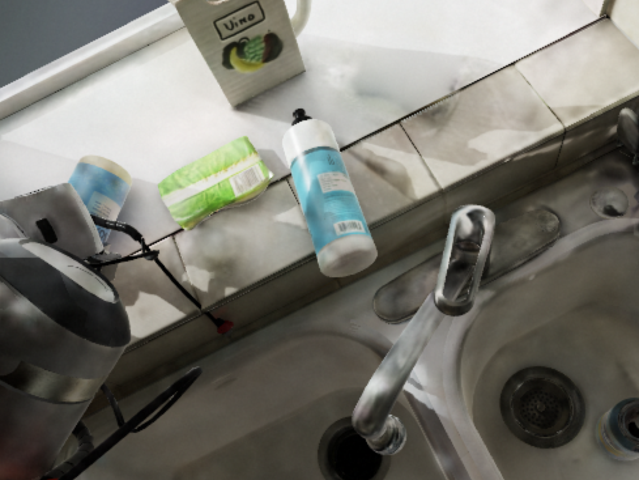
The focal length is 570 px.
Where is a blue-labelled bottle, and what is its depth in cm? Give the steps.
Position in the image: (326, 196)
Edge pixels: (302, 121), (353, 274)
Apparent size = sqrt((353 - 302)**2 + (274 - 121)**2) = 161 px
Real size ~ 18.2 cm
Depth = focal length * real size / apparent size = 570 * 18.2 / 161 = 64.4 cm
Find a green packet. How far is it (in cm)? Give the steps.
Position in the image: (192, 190)
Edge pixels: (168, 209), (262, 159)
Apparent size = sqrt((262 - 168)**2 + (209 - 159)**2) = 106 px
Real size ~ 12.9 cm
Depth = focal length * real size / apparent size = 570 * 12.9 / 106 = 69.4 cm
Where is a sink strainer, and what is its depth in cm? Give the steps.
Position in the image: (553, 410)
Edge pixels: (521, 427), (561, 387)
Apparent size = sqrt((561 - 521)**2 + (427 - 387)**2) = 57 px
Real size ~ 8.3 cm
Depth = focal length * real size / apparent size = 570 * 8.3 / 57 = 83.0 cm
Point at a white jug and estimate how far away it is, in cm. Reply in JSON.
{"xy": [265, 35], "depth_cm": 67.5}
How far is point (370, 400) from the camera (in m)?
0.479
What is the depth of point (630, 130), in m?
0.605
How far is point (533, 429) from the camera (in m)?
0.819
